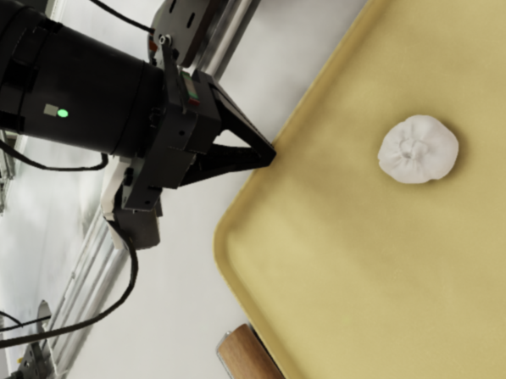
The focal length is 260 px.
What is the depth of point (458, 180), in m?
0.157
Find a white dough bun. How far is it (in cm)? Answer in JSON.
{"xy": [426, 145], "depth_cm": 14.3}
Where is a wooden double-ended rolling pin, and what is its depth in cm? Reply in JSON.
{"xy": [249, 376], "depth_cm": 20.5}
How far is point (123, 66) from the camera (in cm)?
13.2
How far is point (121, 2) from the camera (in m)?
0.402
